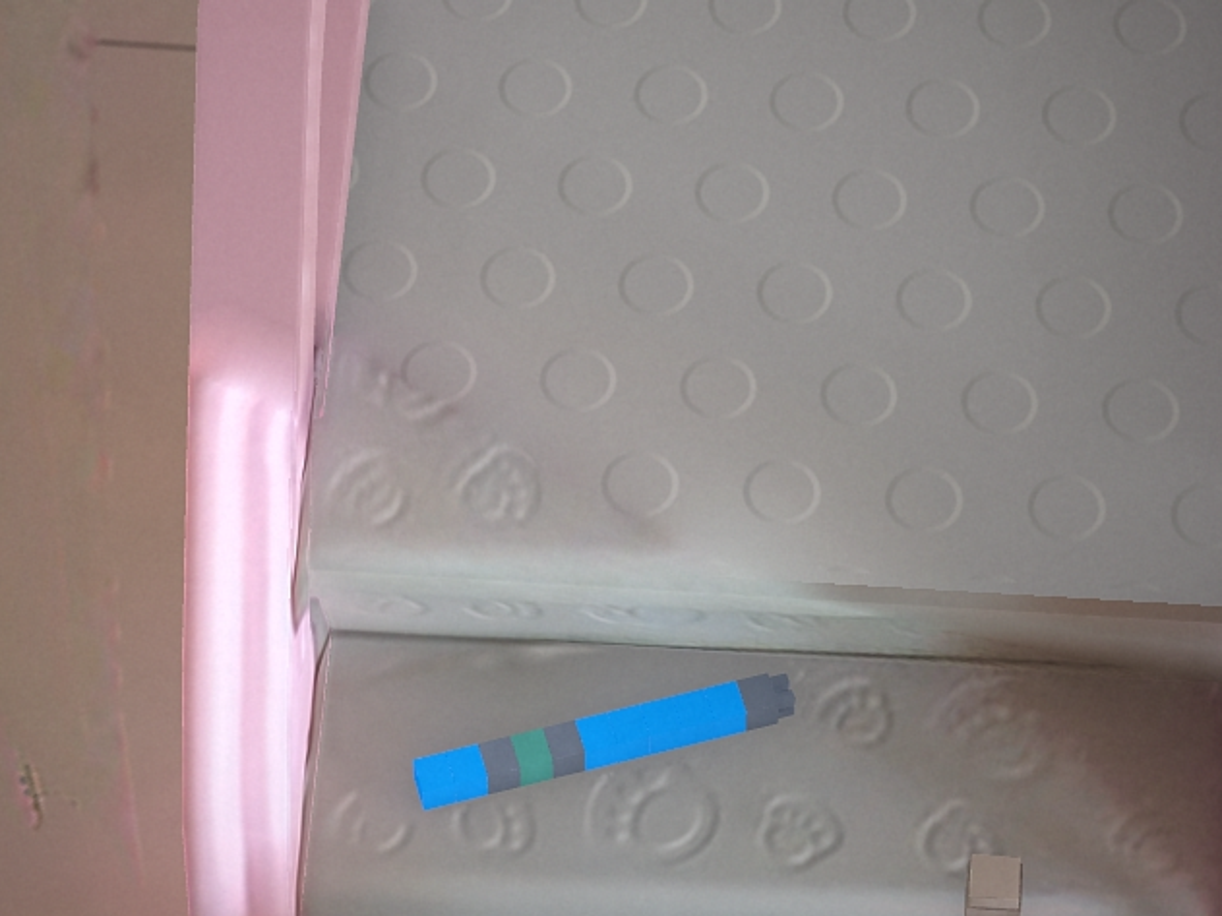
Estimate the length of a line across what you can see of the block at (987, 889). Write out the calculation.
Actual span ≈ 2.1 cm
Edge pixels: (966, 888), (1022, 892)
Span in the image = √((1022 − 966)² + (892 − 888)²) = 56 px
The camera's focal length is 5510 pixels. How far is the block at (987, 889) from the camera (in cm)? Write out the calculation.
Depth = focal length × actual span / span in the image = 5510 × 2.1 / 56 = 206.6 cm
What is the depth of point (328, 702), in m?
2.159
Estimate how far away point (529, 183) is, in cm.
213.7
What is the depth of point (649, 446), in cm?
207.3
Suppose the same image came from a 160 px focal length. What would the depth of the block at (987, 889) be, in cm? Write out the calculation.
Depth = focal length × actual span / span in the image = 160 × 2.1 / 56 = 6.0 cm
